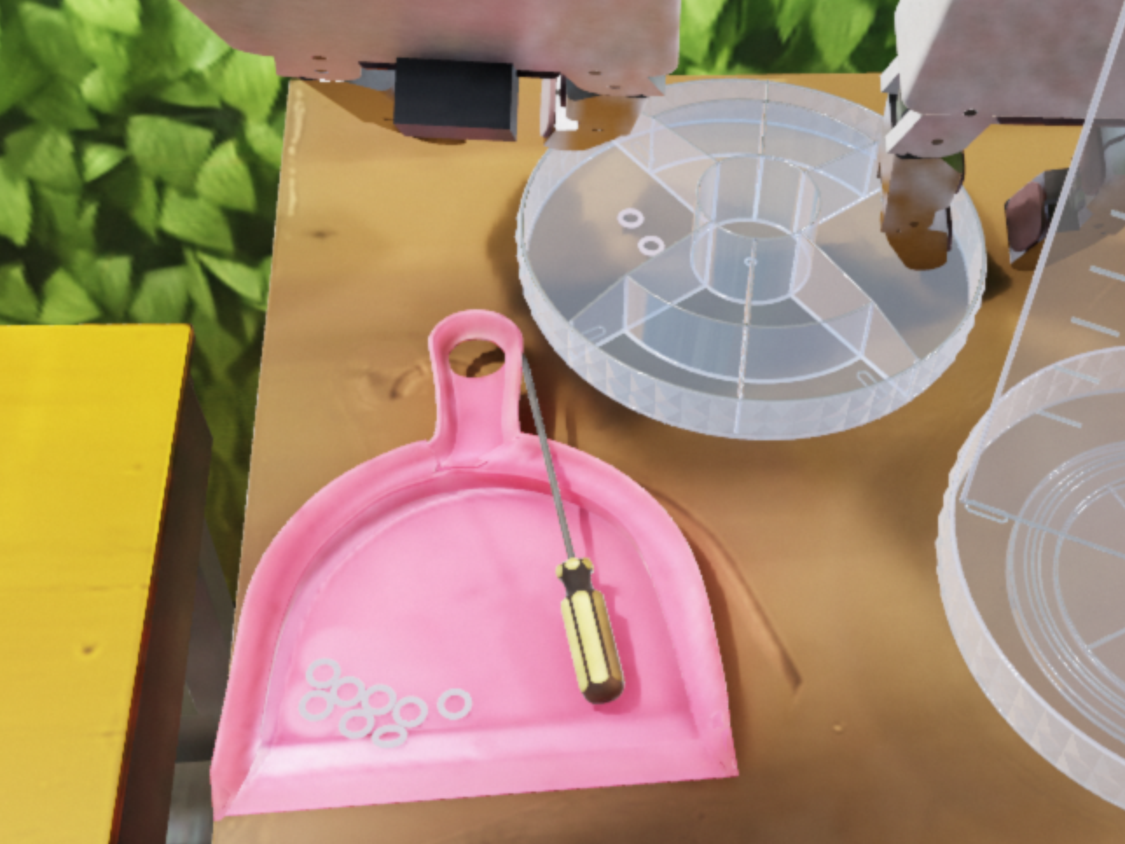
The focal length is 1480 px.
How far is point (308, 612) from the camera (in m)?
0.588
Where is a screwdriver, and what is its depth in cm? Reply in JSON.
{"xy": [608, 685], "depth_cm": 56.1}
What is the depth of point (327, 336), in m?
0.684
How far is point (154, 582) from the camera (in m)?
0.718
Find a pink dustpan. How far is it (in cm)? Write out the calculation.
Location: (467, 532)
Edges: (255, 572), (684, 536)
Span in pixels = √((684 − 255)² + (572 − 536)²) = 431 px
True span ≈ 16.8 cm
Depth = focal length × true span / span in pixels = 1480 × 16.8 / 431 = 57.7 cm
